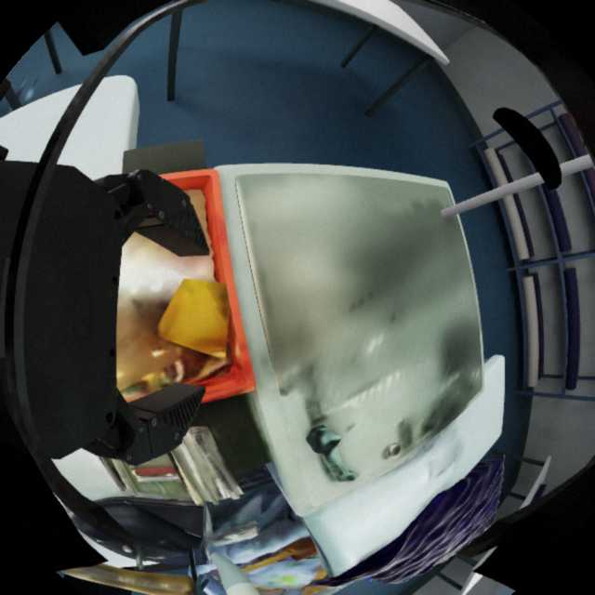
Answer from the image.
Prompt: Tell me how far into the scene the flat yellow scrap near (205,318) sits, measured from the camera. I need it in mm.
Response: about 242 mm

Prompt: What distance is there between pixel (174,442) and the pale cloth near (302,573) in mm?
Response: about 790 mm

Prompt: Let me know the depth of pixel (195,553). I need it in mm.
Response: about 196 mm

Prompt: I'm checking: the pale cloth near (302,573) further than 240 mm from the camera?
Response: yep

Prompt: the depth at pixel (129,276) in mm?
Response: about 216 mm

Prompt: Pixel (174,442) is how far from the camera in mm?
Response: about 122 mm

